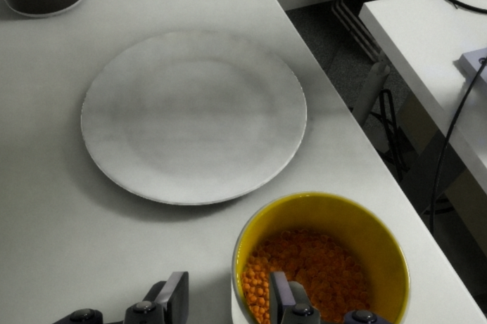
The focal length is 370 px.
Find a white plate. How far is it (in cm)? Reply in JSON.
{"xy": [233, 93], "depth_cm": 33.8}
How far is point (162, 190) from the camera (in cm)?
27.7
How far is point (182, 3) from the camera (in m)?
0.403
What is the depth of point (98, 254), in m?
0.269
